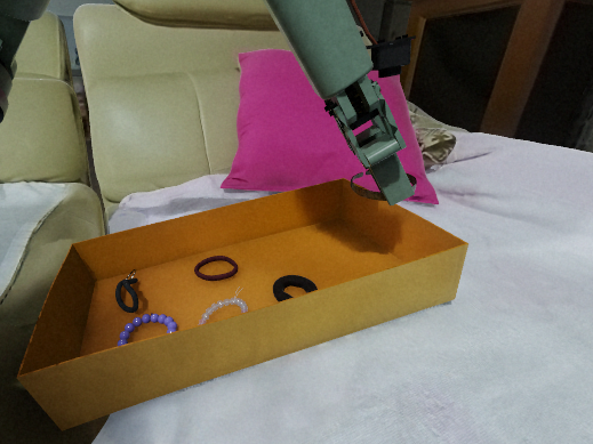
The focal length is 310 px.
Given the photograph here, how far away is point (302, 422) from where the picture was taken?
0.216 m

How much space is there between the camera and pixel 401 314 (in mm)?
306

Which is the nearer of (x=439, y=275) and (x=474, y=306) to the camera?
(x=439, y=275)

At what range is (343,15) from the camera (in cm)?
21.7

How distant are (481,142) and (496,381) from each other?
62.6 cm

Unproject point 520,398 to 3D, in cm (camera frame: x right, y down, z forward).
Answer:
(16.0, 13.2, 25.6)

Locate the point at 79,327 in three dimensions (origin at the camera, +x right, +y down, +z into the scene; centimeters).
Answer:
(-22.3, 10.8, 28.3)

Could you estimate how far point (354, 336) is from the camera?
11.36 inches

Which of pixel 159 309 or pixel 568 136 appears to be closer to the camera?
pixel 159 309

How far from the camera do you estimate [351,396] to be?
0.234 meters

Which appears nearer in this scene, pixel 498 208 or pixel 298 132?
pixel 298 132

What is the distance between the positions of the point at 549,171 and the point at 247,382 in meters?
0.673

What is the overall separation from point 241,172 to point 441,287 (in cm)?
43.3

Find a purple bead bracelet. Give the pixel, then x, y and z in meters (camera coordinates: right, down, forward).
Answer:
(146, 317), at (-0.154, 0.098, 0.293)

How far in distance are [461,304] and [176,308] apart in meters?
0.290

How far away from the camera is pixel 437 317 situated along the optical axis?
314mm

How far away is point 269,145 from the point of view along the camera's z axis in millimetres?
626

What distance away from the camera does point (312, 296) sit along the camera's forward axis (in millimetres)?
248
